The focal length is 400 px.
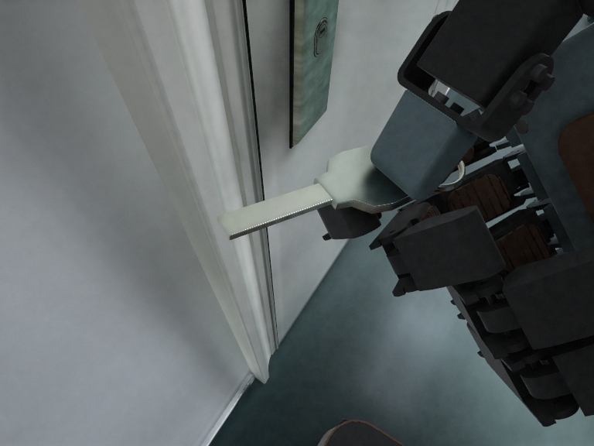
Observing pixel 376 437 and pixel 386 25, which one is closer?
pixel 386 25

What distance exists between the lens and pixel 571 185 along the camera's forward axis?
14.8 centimetres

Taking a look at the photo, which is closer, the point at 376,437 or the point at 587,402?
the point at 587,402

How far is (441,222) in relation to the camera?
12.1 cm

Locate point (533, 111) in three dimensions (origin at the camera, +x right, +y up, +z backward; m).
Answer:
(0.087, 0.041, -0.147)

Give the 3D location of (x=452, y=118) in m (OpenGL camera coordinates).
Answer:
(0.041, 0.027, -0.105)

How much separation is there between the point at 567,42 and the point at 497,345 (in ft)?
0.326

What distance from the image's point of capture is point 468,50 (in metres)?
0.103

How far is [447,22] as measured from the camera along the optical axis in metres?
0.107

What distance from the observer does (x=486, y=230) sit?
0.116 meters

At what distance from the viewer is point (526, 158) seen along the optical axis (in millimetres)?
164

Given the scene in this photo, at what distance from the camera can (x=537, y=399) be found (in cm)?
12.9

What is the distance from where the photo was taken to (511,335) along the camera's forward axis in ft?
0.404

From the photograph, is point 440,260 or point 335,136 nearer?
point 440,260

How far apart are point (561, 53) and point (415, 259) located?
0.083 meters

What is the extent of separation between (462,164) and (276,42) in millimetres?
249

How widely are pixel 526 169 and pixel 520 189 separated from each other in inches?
0.72

